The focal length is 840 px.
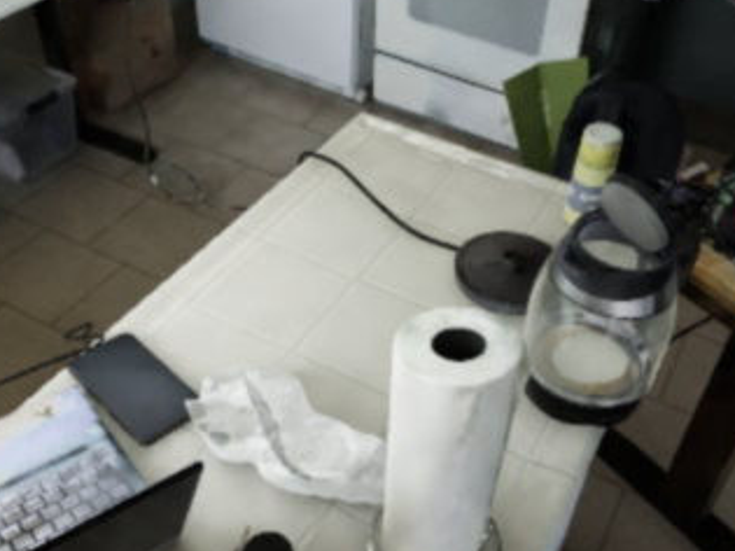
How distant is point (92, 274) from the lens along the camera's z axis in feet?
8.142

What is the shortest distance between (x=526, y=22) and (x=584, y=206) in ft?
5.592

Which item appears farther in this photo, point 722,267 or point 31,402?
point 722,267

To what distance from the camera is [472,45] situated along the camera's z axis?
112.58 inches

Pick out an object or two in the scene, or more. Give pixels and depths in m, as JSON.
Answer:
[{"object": "white paper towel roll", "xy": [458, 437], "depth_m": 0.642}, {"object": "glass electric kettle", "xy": [586, 281], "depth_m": 0.825}, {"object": "white plastic bag", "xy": [316, 451], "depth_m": 0.840}, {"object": "laptop", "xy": [29, 486], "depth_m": 0.839}, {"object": "dark grey box", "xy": [120, 374], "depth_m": 0.960}]

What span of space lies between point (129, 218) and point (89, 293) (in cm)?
34.5

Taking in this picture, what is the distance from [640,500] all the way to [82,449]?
4.774 feet

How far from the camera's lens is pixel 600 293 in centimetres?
82.0

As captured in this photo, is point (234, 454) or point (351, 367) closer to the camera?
point (234, 454)

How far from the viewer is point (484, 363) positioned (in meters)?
0.618

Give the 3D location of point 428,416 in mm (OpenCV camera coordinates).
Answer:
(46, 106, 629)

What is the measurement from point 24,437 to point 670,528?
1.503m

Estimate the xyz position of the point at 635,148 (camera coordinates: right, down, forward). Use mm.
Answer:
(789, -373, 2449)

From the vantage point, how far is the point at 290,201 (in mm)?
1230

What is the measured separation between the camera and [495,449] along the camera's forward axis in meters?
0.680

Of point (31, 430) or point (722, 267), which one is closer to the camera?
point (31, 430)

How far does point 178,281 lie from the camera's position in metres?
1.091

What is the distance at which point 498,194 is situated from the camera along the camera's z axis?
1258 mm
